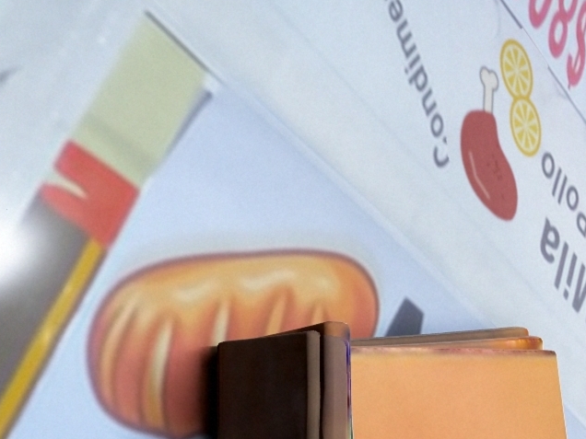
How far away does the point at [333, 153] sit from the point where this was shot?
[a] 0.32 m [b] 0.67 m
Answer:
a
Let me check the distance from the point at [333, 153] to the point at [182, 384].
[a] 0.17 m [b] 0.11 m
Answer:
b
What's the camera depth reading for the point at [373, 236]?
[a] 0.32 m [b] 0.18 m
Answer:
a
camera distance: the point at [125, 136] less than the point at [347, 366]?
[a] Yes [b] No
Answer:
b
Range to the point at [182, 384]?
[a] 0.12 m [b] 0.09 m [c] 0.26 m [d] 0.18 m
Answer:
c
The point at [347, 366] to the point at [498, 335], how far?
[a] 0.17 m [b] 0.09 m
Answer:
a
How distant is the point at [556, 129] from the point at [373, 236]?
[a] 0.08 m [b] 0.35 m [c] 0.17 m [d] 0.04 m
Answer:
c
